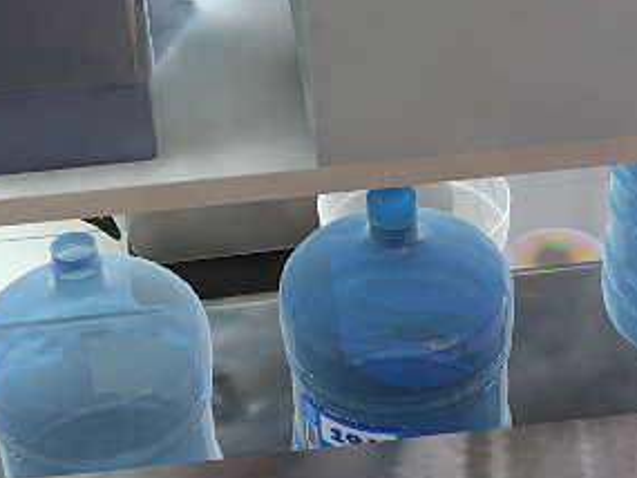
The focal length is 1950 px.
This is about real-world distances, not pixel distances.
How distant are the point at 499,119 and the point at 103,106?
0.368 m

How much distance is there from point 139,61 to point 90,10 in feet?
0.318

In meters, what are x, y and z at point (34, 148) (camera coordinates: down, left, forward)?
(-0.085, 0.268, 1.840)

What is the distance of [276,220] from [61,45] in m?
1.044

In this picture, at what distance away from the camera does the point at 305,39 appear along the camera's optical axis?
5.836 ft

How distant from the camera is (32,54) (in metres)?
1.776

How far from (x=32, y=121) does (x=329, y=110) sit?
0.914ft

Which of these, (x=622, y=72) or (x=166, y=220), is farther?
(x=166, y=220)

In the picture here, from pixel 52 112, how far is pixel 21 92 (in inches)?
1.41

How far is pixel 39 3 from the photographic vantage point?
174.4cm

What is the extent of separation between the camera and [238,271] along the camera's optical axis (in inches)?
111.40

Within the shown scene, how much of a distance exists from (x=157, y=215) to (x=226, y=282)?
144mm

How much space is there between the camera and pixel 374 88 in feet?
5.849

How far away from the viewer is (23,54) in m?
1.775

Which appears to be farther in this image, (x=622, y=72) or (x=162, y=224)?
(x=162, y=224)

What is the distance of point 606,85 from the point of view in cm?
180.4

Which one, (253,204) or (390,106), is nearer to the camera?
(390,106)

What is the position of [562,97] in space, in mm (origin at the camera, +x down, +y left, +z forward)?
(-131, -225, 1807)

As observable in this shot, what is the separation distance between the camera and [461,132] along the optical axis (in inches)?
71.74

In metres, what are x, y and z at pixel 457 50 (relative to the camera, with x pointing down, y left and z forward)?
(-0.170, -0.125, 1.765)

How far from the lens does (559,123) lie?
1.826m
